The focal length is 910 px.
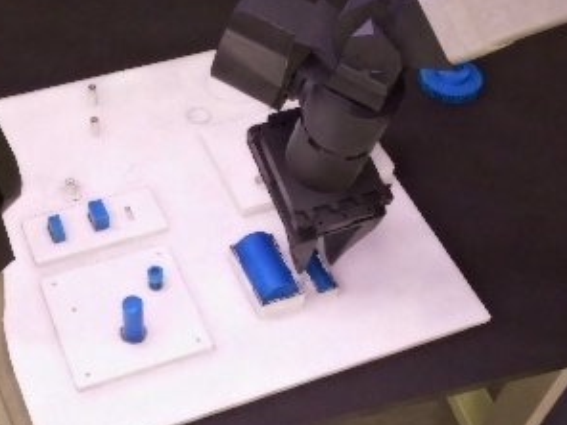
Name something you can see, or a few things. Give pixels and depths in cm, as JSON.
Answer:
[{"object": "large blue gear", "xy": [472, 77], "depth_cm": 94.7}, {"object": "thick blue cylinder", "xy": [276, 272], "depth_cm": 72.3}]

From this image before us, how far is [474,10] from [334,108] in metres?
0.115

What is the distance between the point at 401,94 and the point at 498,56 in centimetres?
42.5

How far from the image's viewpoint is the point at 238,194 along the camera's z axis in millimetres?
799

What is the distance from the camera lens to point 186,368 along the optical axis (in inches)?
27.34

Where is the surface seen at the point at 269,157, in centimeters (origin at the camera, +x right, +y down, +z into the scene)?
(-1.1, -4.0, 68.6)

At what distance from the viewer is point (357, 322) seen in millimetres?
740

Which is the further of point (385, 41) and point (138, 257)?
point (138, 257)

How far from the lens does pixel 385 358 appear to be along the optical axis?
728mm

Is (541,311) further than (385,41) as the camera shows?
Yes

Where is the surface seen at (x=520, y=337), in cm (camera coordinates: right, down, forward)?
(19.3, 10.3, 75.5)

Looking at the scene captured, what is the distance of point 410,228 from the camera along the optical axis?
812 mm

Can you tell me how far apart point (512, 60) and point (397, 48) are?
0.488 m

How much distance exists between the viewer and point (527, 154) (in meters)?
0.897

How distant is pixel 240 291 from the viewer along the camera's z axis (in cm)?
74.7

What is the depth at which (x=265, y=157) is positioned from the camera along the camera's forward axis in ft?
2.300

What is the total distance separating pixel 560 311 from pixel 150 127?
40.2 centimetres
